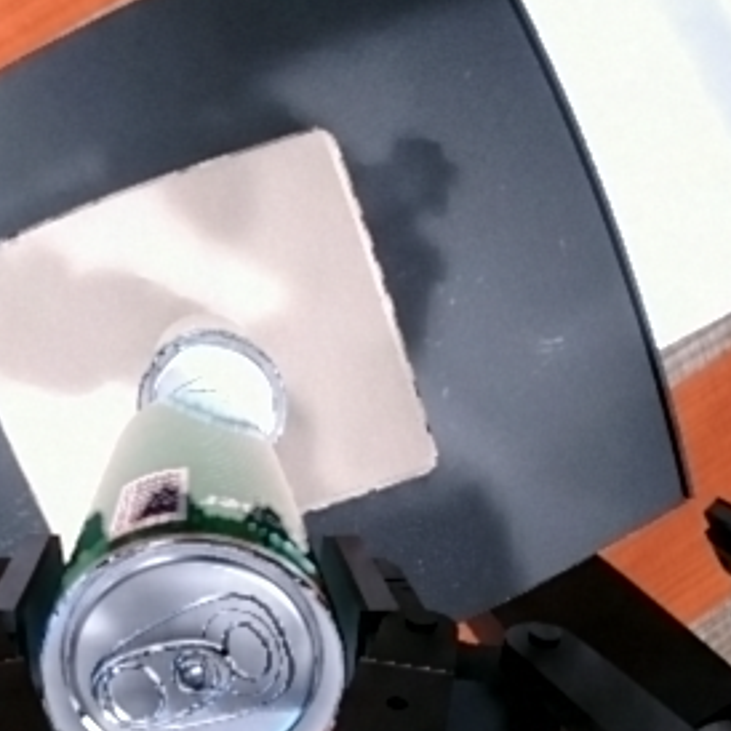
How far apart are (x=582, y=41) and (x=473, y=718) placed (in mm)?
520

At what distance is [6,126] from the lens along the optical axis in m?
0.435

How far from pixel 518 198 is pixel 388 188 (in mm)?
91

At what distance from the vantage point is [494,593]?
1.833ft

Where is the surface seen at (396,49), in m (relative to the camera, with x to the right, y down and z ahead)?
(0.026, -0.207, 0.485)

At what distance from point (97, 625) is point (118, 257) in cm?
28.7

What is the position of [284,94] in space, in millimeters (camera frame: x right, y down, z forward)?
(-46, -173, 473)

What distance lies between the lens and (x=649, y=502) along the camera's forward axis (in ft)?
1.898

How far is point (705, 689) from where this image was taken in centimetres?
56.9

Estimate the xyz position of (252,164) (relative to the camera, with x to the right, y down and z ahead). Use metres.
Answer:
(-0.054, -0.102, 0.382)

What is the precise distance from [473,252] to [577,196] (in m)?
0.090

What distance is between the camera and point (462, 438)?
1.749 ft

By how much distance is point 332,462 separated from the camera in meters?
0.409

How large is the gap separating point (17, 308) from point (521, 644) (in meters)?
0.331

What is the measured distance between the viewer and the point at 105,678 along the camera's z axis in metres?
0.114

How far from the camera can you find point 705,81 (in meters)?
0.543

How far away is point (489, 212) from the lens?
0.514 m

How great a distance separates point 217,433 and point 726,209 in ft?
1.698
